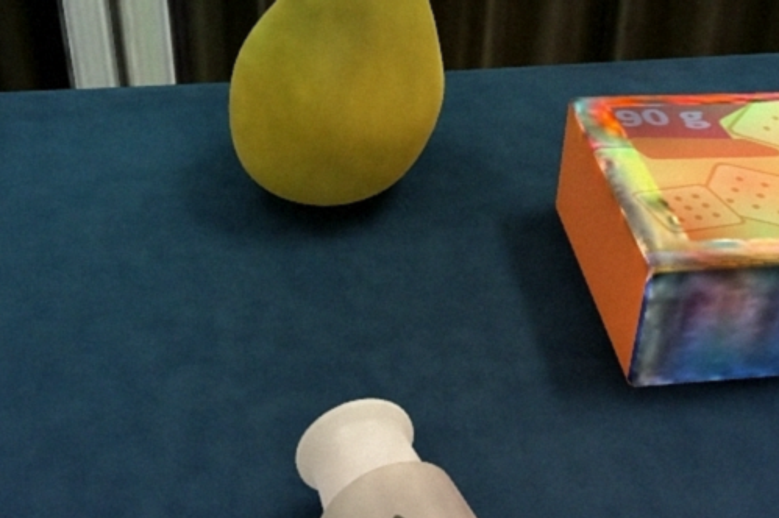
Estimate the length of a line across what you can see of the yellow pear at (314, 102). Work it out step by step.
Real size ≈ 7.0 cm
Opposite edges: (229, 102), (441, 102)
Apparent size = 441 − 229 = 212 px
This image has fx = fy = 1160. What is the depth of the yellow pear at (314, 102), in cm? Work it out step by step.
Depth = focal length × real size ÷ apparent size = 1160 × 7.0 ÷ 212 = 38.3 cm
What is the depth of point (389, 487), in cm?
25.7
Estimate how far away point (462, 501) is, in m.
0.265
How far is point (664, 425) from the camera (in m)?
0.329
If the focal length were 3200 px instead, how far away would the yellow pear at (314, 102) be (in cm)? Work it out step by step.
Depth = focal length × real size ÷ apparent size = 3200 × 7.0 ÷ 212 = 105.7 cm
